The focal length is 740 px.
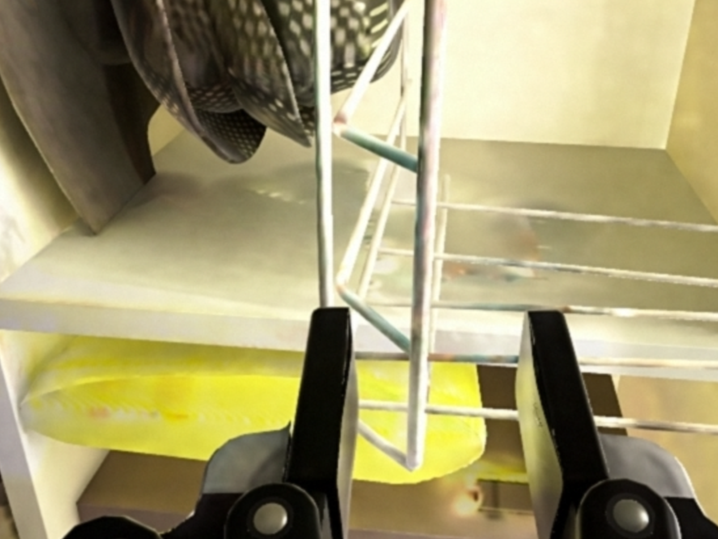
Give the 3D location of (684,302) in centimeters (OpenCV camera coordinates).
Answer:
(16.9, 1.7, 37.7)

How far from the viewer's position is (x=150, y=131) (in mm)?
569

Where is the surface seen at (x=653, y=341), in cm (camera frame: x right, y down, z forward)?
(13.9, 3.4, 34.4)

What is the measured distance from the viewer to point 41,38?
1.246 ft

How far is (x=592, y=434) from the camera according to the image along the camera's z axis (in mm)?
103

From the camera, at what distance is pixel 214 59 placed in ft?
1.276

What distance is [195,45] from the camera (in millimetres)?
378

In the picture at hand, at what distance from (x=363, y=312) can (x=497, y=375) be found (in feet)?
1.367

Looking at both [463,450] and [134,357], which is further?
[134,357]

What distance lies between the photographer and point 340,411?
0.360ft

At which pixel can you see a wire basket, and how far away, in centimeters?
(435, 32), 15.4 centimeters

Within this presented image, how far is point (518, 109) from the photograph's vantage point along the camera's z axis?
1.982ft

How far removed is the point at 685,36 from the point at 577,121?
10.2 centimetres

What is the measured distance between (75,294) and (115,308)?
1.04 inches

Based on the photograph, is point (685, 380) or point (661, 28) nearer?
point (685, 380)

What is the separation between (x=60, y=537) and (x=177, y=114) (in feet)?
0.911

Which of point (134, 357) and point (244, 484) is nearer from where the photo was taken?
point (244, 484)

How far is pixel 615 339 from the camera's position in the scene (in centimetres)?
34.6
